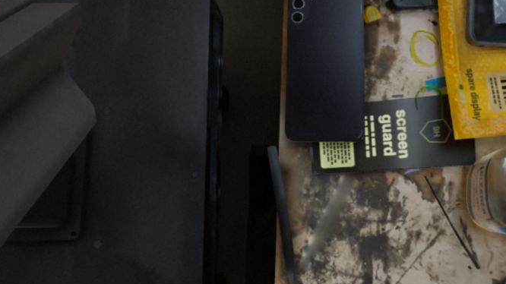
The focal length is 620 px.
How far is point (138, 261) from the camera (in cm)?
84.8
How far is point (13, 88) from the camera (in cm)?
8.0
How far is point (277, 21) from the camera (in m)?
1.369
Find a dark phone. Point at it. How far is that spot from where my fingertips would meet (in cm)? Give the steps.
Where the fingertips would meet: at (314, 41), depth ~ 11.3 cm
Dark phone: at (338, 88), depth ~ 57.6 cm
Forward = object depth - fingertip depth = 57.6 - 11.3 = 46.3 cm
Right of the fingertips ~ 3.0 cm
Down from the fingertips ~ 2.3 cm
Straight-line distance = sqrt(forward**2 + right**2 + down**2) = sqrt(46.3**2 + 3.0**2 + 2.3**2) = 46.5 cm
